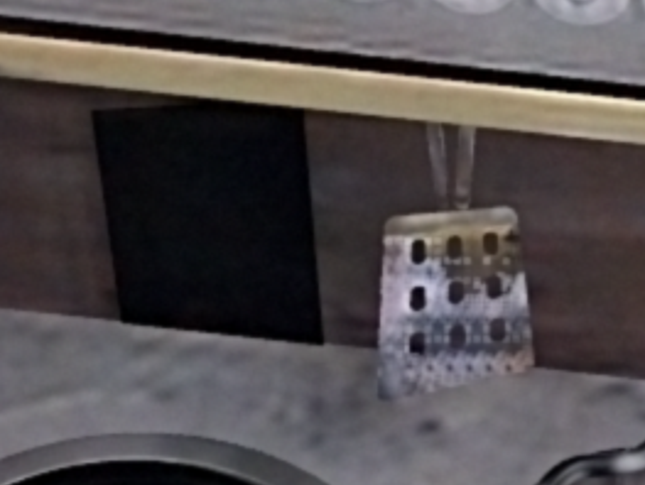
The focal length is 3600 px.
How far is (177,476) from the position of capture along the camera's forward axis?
2.535 ft

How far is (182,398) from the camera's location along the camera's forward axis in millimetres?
813

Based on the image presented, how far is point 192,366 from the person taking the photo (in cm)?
82.0

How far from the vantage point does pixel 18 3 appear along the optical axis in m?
0.541

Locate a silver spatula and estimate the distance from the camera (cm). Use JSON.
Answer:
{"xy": [516, 349], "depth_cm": 73.5}

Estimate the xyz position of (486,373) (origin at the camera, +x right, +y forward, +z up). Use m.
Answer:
(0.034, 0.738, -0.027)

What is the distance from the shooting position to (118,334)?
2.715 ft

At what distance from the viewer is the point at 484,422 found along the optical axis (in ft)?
2.634

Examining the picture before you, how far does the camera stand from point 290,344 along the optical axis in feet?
2.698

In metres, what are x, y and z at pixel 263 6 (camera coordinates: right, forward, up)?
(-0.009, 0.531, 0.035)

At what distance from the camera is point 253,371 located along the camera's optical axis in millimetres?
817
